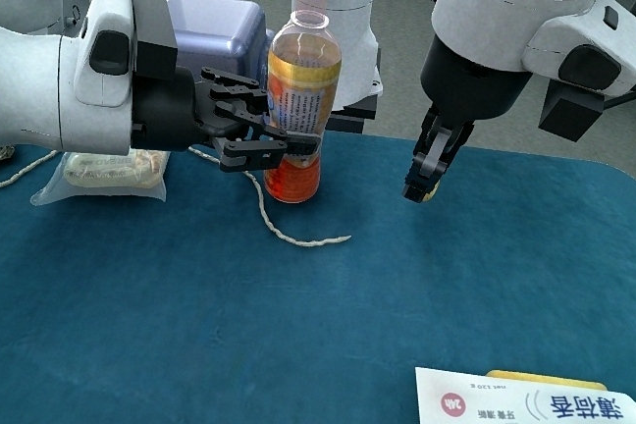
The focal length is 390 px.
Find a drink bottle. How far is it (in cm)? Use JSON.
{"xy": [300, 73], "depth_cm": 33.0}
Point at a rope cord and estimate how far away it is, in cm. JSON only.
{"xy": [262, 211], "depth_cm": 45.6}
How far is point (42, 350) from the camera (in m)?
0.342
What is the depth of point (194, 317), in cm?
37.1
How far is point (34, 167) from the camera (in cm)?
48.6
